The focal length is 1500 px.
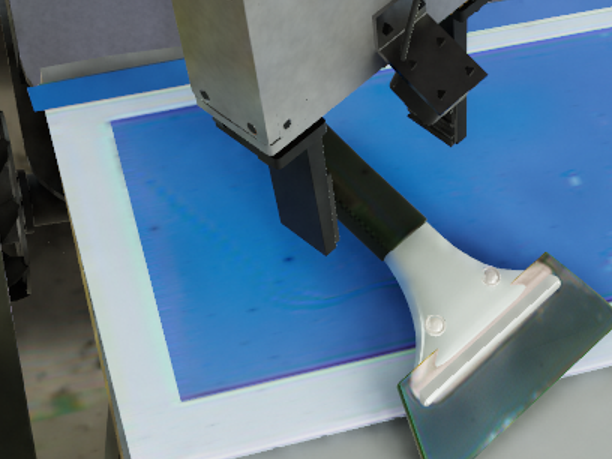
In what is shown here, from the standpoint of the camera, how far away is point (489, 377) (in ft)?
2.221

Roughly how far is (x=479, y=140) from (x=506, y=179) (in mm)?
24

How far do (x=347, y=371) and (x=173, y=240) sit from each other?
0.101 m

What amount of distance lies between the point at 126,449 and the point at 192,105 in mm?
173

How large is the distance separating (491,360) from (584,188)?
0.372 feet

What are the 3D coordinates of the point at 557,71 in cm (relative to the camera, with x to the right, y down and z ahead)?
(12.8, -8.1, 76.7)

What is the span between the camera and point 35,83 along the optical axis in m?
1.228

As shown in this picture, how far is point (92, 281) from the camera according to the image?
26.79 inches

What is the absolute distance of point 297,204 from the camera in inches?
24.93

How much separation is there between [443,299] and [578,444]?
0.092 metres

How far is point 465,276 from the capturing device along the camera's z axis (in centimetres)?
67.9

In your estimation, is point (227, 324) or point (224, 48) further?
point (227, 324)

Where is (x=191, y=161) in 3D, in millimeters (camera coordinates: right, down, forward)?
(-55, -33, 713)

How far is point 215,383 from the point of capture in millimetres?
668

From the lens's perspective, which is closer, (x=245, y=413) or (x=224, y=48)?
(x=224, y=48)

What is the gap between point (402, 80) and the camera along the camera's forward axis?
0.580 meters

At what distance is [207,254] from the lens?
69.4 centimetres

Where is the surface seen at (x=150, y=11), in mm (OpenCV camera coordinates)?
(-133, -187, 1275)

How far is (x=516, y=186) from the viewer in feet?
2.408

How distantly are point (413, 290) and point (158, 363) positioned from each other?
0.119 meters
